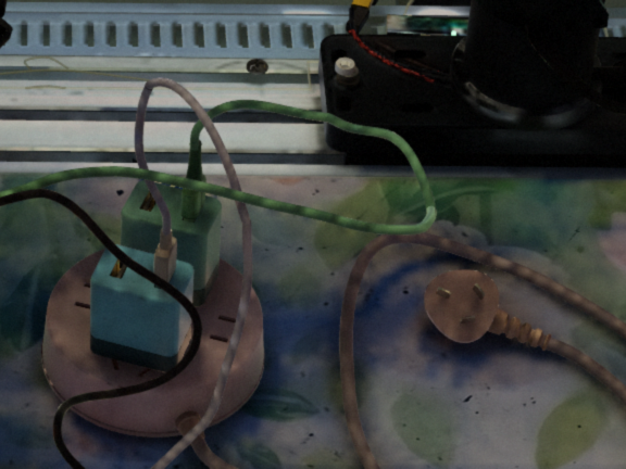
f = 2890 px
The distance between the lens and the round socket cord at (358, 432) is 1.3 meters.
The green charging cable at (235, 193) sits 1.0 meters from the camera.
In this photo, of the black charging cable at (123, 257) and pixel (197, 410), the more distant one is pixel (197, 410).
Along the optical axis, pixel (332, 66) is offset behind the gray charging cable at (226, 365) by 0.3 meters.
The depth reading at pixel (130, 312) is 1.2 meters.
